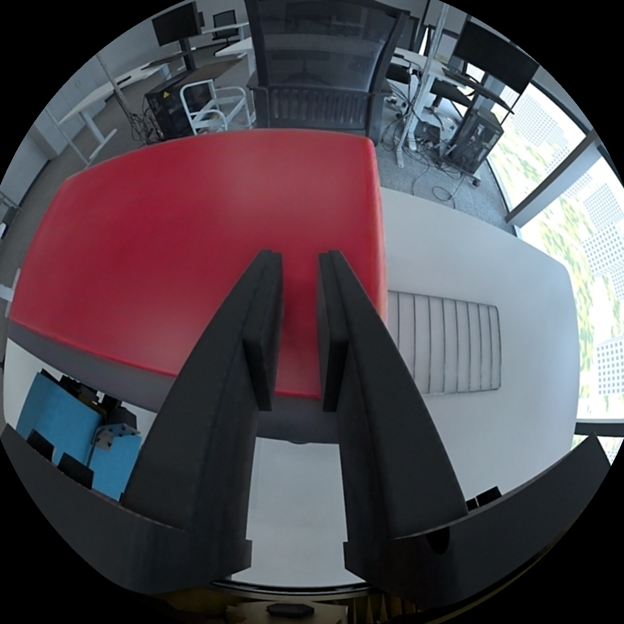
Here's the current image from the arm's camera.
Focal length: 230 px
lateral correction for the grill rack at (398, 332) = Right.
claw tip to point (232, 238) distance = 0.047 metres.
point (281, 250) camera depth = 0.098 metres.
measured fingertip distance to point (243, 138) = 0.122 metres.
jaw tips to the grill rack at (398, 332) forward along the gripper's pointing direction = 0.159 metres.
